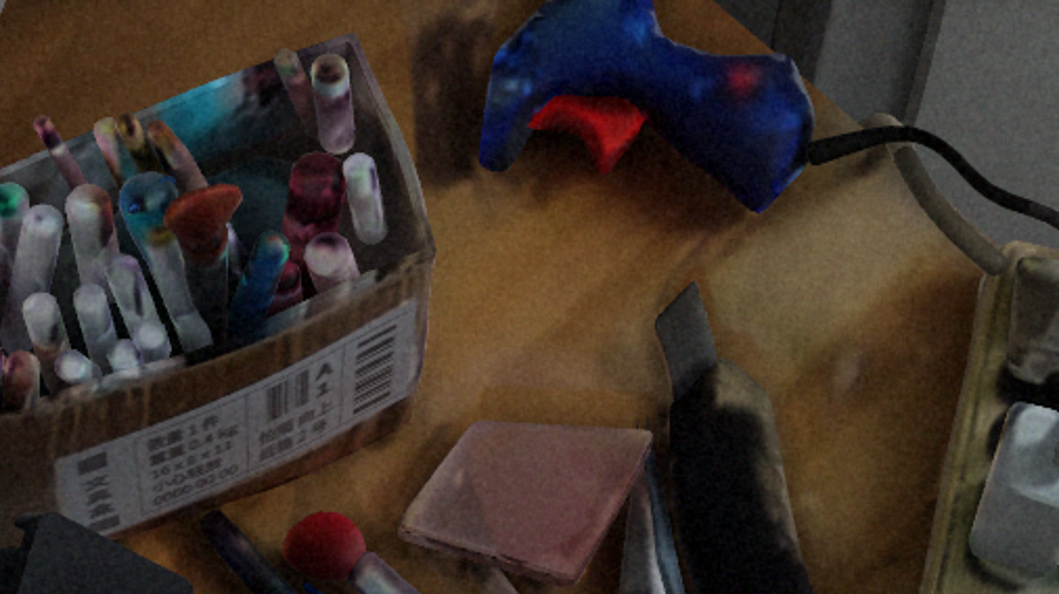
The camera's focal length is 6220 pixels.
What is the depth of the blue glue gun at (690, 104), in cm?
211.7
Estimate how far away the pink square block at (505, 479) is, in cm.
206.2
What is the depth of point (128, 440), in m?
1.983
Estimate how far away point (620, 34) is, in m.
2.121
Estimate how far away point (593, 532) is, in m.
2.044
